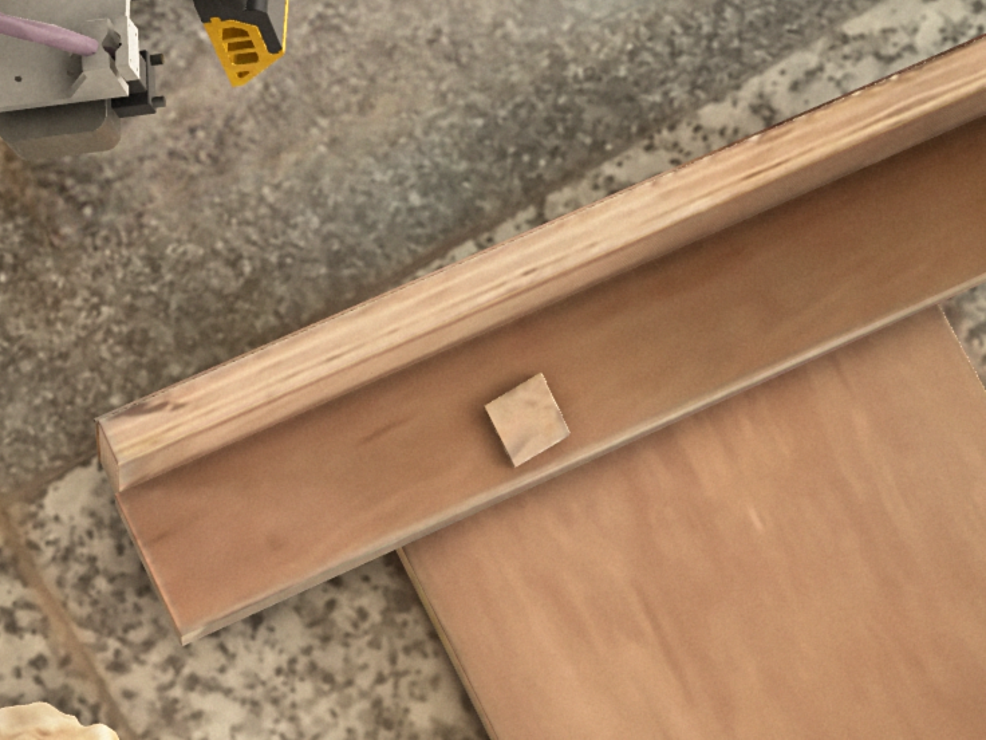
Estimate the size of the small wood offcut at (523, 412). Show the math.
True size ≈ 2.9 cm
Opposite edges: (511, 389), (542, 450)
Apparent size = sqrt((542 - 511)^2 + (450 - 389)^2) = 68 px
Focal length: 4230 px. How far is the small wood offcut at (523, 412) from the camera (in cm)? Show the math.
Distance from the camera = focal length * true size / apparent size = 4230 * 2.9 / 68 = 180.4 cm
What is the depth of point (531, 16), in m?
1.857
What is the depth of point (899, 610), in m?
1.763
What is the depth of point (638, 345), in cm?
177.2
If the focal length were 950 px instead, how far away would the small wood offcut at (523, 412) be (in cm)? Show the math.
Distance from the camera = focal length * true size / apparent size = 950 * 2.9 / 68 = 40.5 cm
